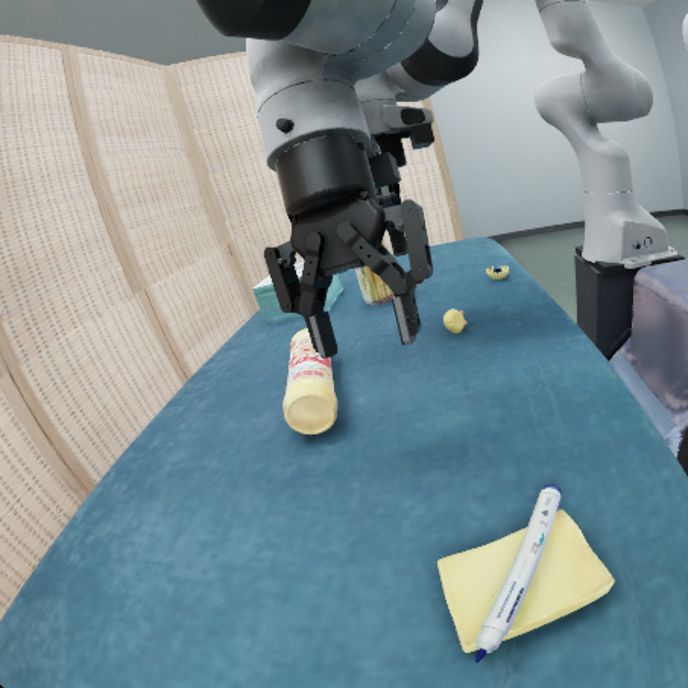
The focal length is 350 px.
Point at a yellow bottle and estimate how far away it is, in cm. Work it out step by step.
Pixel: (315, 377)
Opposite edges: (287, 381), (332, 381)
Apparent span = 332 − 287 = 45 px
Physical span ≈ 5.2 cm
Depth = focal length × physical span ÷ apparent span = 350 × 5.2 ÷ 45 = 40.4 cm
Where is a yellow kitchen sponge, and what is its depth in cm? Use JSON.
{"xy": [564, 576], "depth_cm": 14.7}
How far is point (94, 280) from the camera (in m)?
0.66
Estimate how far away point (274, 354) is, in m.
0.62
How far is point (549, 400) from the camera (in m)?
0.32
